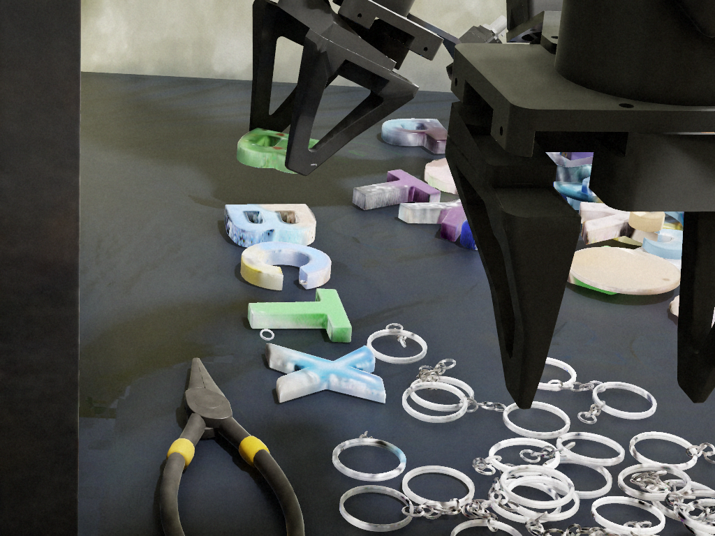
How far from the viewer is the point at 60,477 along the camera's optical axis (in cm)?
42.5

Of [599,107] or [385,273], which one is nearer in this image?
[599,107]

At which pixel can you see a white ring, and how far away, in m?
(528, 514), 0.539 m

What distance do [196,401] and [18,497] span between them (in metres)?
0.18

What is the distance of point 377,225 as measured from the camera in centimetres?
80.7

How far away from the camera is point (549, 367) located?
2.173 ft

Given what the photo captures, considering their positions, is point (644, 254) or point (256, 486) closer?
point (256, 486)

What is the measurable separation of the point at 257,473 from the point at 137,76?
1.752 feet

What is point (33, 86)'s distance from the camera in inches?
14.56

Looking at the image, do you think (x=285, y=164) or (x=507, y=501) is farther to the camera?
(x=285, y=164)

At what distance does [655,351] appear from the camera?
687 mm

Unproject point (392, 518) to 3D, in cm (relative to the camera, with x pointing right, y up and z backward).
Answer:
(1.3, -9.3, -53.8)

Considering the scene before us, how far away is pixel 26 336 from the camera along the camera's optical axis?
39.5cm

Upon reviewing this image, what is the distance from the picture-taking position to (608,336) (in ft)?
2.29

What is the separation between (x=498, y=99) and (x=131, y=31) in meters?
0.69

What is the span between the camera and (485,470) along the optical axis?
1.886 ft

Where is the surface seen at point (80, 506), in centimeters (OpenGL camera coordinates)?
(-10.1, -8.7, -52.9)

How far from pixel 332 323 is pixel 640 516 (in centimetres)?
17.9

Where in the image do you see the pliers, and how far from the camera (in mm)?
(202,408), 582 mm
